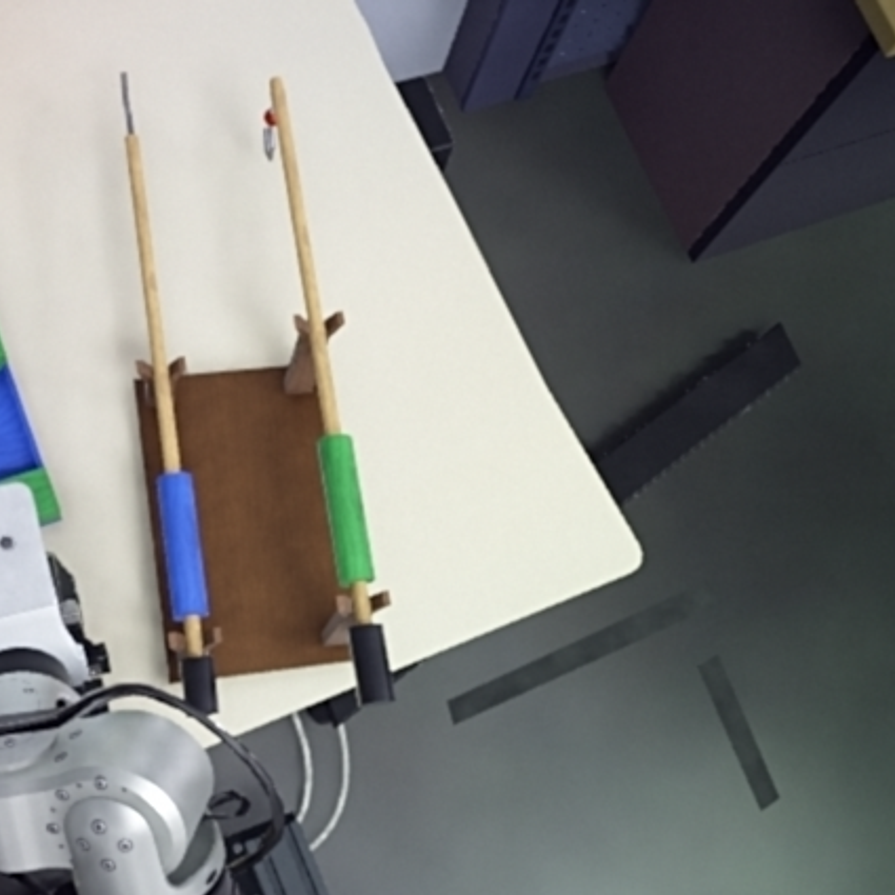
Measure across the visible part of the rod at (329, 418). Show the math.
True size ≈ 36.1 cm
Edges: (271, 77), (378, 705)
Size in pixels = √((378 − 271)² + (705 − 77)²) = 637 px
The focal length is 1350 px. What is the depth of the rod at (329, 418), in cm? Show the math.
Depth = focal length × true size ÷ size in pixels = 1350 × 36.1 ÷ 637 = 76.5 cm
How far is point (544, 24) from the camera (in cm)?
167.6
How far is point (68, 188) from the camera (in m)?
0.84
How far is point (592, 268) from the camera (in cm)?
177.9
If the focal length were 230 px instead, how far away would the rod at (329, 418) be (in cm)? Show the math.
Depth = focal length × true size ÷ size in pixels = 230 × 36.1 ÷ 637 = 13.0 cm
